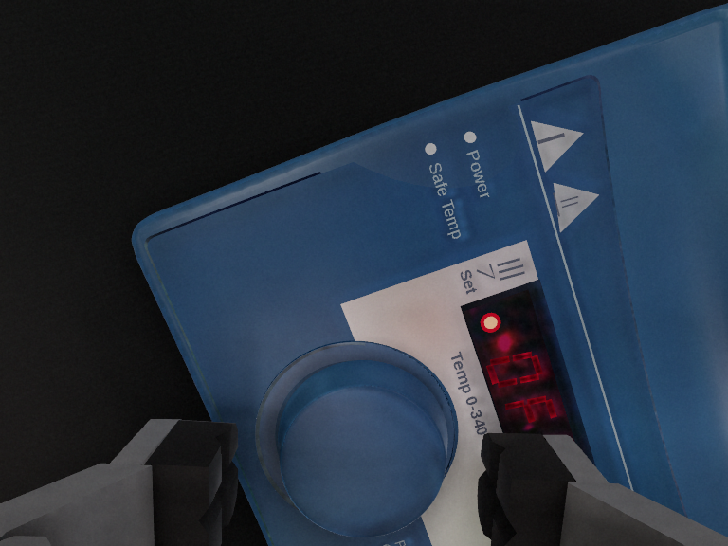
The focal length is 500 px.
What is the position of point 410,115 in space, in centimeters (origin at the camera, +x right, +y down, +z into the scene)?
(0.9, -3.0, 9.6)

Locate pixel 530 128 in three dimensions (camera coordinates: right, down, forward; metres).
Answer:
(0.032, -0.027, 0.095)

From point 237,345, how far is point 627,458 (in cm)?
8.6

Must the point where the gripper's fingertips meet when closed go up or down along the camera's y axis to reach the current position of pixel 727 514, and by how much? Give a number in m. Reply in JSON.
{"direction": "down", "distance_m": 0.018}

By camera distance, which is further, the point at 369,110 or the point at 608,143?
the point at 369,110

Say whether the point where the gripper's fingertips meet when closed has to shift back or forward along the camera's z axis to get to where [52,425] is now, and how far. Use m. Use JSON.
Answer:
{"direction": "forward", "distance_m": 0.029}

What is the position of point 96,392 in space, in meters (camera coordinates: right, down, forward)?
(-0.067, 0.030, 0.125)

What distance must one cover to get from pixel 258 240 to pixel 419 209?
0.032m

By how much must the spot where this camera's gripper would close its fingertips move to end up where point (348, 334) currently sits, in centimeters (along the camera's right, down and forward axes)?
(-0.2, -2.2, 0.9)

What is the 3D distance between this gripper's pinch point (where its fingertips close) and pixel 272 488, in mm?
27

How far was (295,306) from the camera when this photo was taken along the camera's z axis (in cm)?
10.1

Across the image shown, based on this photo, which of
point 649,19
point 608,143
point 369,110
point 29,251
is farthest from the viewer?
point 649,19

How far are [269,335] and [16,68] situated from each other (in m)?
0.087

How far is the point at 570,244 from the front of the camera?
0.099 metres

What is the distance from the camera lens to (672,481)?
10.8 cm

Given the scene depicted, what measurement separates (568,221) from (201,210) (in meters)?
0.072

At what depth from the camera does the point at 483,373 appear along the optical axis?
10.4cm

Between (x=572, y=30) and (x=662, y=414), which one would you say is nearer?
(x=662, y=414)

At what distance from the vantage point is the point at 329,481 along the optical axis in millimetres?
96

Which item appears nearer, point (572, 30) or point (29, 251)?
point (29, 251)

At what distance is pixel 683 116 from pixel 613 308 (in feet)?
0.127

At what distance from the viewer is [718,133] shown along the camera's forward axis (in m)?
0.094

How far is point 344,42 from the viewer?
0.138 meters

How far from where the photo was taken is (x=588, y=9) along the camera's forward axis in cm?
16.1

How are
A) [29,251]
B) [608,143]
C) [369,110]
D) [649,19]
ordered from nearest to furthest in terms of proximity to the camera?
[608,143] → [29,251] → [369,110] → [649,19]

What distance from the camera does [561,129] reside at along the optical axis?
3.74 inches

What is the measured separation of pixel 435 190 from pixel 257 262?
0.124ft
